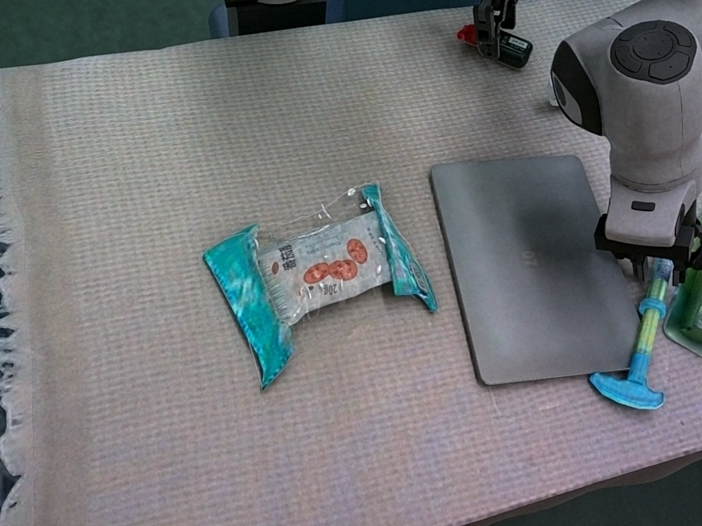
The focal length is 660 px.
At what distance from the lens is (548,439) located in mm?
736

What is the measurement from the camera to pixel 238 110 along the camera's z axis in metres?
0.91

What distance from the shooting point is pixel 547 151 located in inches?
36.51

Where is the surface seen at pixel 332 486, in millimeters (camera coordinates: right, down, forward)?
(-19, 233, 692)

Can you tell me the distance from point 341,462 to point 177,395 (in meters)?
0.19

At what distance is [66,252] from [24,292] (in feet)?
0.21

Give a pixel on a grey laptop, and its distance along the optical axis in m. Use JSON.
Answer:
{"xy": [573, 288], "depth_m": 0.811}

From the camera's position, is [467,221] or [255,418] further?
[467,221]

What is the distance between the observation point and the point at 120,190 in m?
0.84

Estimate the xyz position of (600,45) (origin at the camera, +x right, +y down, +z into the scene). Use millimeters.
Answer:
(234, -205, 623)

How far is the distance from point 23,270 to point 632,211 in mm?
673

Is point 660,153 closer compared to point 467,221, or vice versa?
point 660,153

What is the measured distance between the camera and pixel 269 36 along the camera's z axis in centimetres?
98.2

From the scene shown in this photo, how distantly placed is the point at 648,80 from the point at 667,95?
2.1 cm

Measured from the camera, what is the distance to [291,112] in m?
0.92

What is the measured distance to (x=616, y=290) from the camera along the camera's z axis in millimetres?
816

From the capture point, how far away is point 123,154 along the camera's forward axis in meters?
0.86

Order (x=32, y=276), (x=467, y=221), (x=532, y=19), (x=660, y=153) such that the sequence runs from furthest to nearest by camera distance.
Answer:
1. (x=532, y=19)
2. (x=467, y=221)
3. (x=32, y=276)
4. (x=660, y=153)
